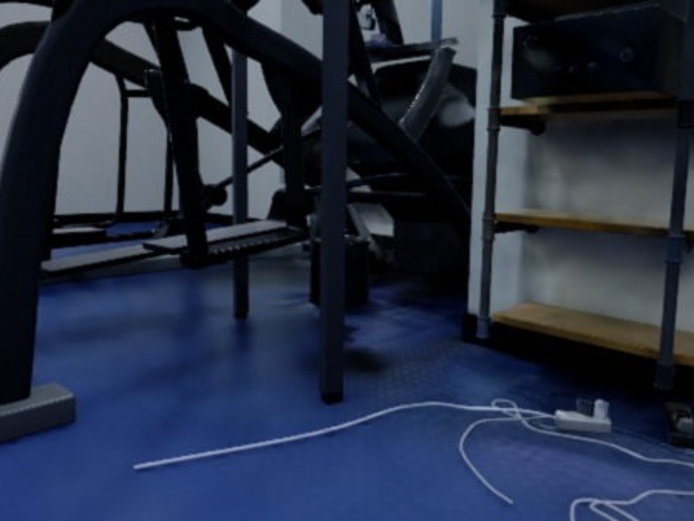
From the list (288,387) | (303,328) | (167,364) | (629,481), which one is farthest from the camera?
(303,328)

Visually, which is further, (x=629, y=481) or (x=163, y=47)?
(x=163, y=47)

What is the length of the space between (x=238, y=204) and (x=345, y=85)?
85.6cm

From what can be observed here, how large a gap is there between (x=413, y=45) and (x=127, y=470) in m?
1.69

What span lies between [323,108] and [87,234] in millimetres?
1588

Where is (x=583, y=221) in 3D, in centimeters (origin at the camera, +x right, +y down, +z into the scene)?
(52.9, -8.6, 127.1)

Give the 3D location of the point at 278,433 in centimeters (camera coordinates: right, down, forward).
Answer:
(-13.2, 34.1, 118.3)

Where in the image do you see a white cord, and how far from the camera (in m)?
(597, 501), 0.923 m

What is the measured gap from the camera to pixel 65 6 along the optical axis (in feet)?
3.78

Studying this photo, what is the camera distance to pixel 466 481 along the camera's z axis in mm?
999

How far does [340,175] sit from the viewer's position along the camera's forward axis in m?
1.25

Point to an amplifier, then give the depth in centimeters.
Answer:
(575,50), 113.7 centimeters

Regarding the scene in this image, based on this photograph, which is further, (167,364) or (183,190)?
(167,364)

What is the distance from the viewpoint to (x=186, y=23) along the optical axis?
2.07 meters

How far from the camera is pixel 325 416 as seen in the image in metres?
1.26

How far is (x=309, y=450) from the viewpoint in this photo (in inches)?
43.79

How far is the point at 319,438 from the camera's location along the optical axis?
116.1cm

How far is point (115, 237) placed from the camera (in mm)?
2600

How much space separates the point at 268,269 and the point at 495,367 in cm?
165.6
